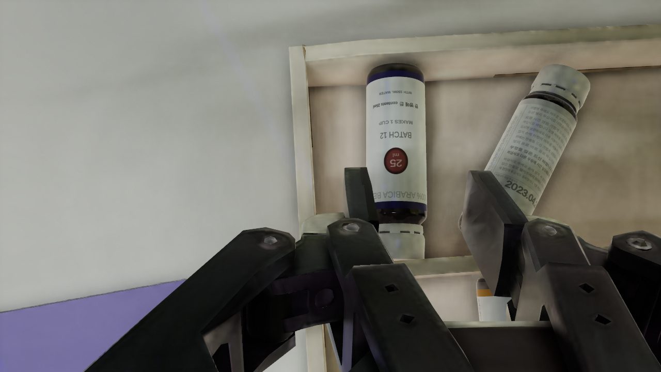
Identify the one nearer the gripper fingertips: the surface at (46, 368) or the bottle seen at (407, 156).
Checking the surface at (46, 368) against the bottle seen at (407, 156), the one nearer my gripper is the bottle seen at (407, 156).

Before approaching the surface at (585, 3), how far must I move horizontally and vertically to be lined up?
The end effector points straight at the surface at (585, 3) after shifting 97 millimetres to the right and 45 millimetres up.

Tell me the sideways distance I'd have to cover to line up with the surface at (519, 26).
I need to move sideways to line up with the surface at (519, 26), and the move is 64 millimetres to the right.

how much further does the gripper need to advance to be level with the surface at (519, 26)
Along where the gripper points, the separation between its tips and the surface at (519, 26) is 104 millimetres.

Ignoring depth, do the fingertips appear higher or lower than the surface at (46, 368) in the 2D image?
The fingertips are higher in the 2D image.

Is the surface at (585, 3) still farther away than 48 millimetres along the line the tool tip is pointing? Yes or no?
Yes

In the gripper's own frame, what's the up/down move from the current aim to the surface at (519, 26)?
In the wrist view, the vertical jog that puts the tool tip in line with the surface at (519, 26) is 36 millimetres up.

